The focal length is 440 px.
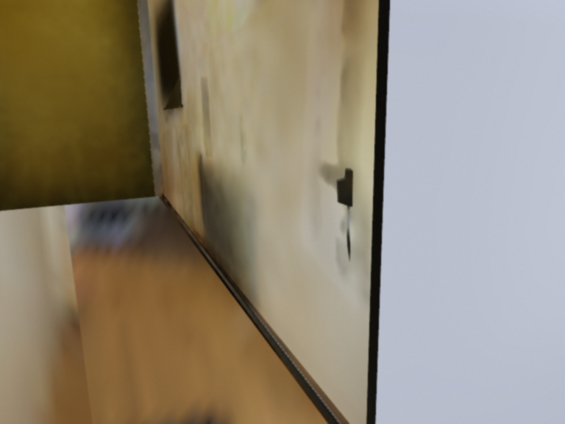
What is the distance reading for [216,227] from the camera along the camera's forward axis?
2627 mm

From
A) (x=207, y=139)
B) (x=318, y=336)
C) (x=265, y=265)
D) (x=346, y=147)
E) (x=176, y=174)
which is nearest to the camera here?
(x=346, y=147)

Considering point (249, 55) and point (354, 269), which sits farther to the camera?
point (249, 55)

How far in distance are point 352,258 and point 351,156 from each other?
10.65 inches

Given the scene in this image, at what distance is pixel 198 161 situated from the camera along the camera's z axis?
2.923 metres

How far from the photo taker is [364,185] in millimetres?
1079

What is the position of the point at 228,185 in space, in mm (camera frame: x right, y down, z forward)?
(-281, -135, 2273)

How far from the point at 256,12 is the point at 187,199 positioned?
2068 millimetres

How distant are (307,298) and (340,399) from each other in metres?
0.326

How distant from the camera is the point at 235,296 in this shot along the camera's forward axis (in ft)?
7.203

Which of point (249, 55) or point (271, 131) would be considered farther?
point (249, 55)

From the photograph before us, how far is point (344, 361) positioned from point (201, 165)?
185.4 cm

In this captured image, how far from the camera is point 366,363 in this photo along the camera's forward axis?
1162mm

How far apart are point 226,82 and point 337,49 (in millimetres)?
1079

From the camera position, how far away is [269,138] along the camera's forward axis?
164.8cm

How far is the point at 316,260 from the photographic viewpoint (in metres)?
1.380

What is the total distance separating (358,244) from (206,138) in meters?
1.711

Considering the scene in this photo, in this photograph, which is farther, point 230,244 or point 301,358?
point 230,244

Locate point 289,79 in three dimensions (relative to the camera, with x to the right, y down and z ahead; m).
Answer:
(0.023, -0.431, 1.423)

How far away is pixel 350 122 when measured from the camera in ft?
3.632

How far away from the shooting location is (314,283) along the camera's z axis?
4.638 feet

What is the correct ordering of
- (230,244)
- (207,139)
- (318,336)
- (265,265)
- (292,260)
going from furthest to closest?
(207,139) → (230,244) → (265,265) → (292,260) → (318,336)

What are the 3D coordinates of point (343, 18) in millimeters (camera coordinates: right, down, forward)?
(150, -481, 1086)
